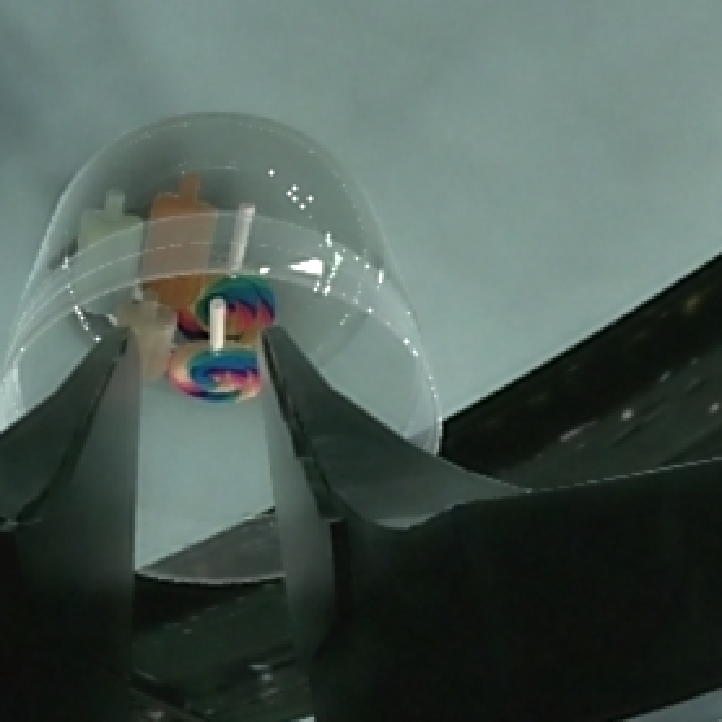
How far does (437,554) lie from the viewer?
0.039 meters

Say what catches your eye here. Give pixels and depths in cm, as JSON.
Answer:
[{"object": "rainbow swirl lollipop", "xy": [193, 375], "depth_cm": 17.9}]

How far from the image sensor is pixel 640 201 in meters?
0.184

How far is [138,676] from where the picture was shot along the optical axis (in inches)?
11.62

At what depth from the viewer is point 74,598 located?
7.9 cm

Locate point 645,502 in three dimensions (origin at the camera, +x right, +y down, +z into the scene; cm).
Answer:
(1.5, 0.8, 3.7)

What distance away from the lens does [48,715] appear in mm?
68

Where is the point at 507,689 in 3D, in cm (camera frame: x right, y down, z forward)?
(0.7, 1.5, 3.1)

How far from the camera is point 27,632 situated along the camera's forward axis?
64 millimetres

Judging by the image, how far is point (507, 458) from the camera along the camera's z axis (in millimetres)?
237

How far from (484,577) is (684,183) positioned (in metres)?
0.181

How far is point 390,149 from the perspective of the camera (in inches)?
6.42
